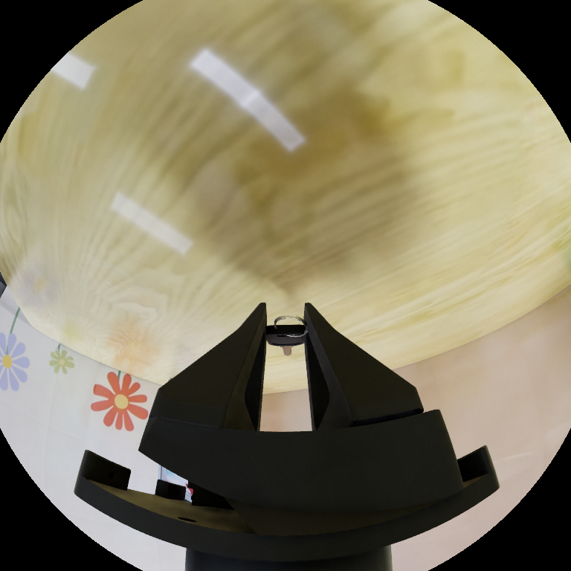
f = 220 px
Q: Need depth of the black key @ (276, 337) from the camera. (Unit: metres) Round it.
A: approx. 0.11 m
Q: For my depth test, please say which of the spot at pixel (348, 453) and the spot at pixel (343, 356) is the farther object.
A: the spot at pixel (343, 356)
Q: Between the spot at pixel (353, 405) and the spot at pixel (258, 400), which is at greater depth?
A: the spot at pixel (258, 400)
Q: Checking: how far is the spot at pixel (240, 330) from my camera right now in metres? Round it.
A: approx. 0.08 m
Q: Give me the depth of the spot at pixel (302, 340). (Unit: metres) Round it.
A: approx. 0.11 m
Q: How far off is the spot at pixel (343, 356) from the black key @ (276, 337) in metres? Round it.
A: approx. 0.06 m
